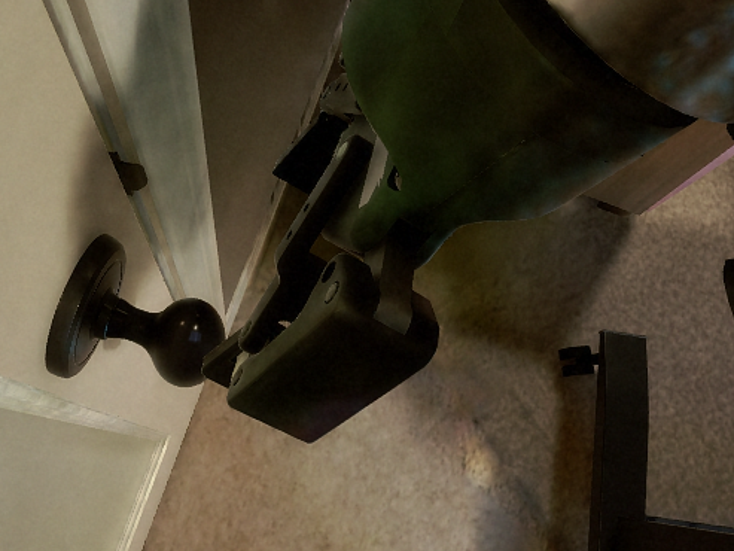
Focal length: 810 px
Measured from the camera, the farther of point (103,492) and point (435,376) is point (435,376).
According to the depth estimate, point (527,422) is 1.3 m from the camera.
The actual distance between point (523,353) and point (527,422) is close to 0.1 m.
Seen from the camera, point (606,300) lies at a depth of 1.4 m.
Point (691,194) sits 1.4 m from the camera.
